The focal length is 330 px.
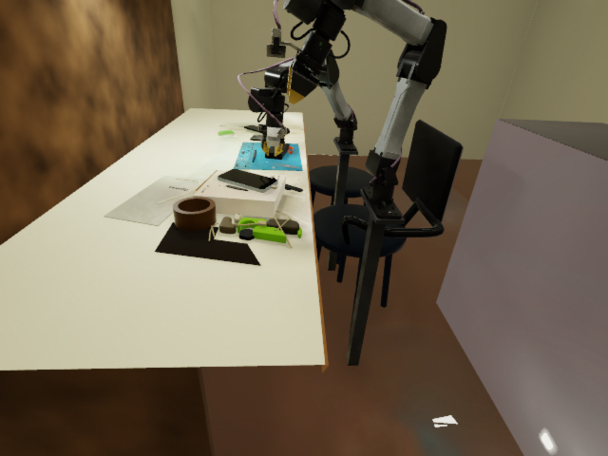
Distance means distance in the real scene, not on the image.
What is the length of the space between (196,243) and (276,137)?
480mm

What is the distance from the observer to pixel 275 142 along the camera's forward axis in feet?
3.500

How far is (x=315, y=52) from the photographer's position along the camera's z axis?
0.714 metres

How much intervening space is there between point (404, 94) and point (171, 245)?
0.660 m

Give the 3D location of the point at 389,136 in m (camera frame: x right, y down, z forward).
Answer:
(0.221, -0.239, 0.864)

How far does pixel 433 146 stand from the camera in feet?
3.982

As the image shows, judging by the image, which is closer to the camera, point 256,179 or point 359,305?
point 256,179

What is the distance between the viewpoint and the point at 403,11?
28.51 inches

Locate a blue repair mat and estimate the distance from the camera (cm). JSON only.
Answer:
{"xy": [288, 160], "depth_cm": 129.1}

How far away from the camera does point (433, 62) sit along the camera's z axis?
0.776 m

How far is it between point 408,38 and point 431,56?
2.71 inches

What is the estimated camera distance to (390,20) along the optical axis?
0.726 m

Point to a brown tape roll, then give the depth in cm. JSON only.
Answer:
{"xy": [186, 220], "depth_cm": 78.0}

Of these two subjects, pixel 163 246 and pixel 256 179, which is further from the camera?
pixel 256 179

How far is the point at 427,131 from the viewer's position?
1.270 m

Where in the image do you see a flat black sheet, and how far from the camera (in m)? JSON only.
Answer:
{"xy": [185, 245], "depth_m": 0.739}

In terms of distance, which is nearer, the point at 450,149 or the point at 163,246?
the point at 163,246

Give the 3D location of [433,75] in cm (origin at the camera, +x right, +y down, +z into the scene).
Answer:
(31.0, -36.4, 79.3)

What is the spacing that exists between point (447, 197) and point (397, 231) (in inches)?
8.85

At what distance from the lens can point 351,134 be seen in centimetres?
147.8
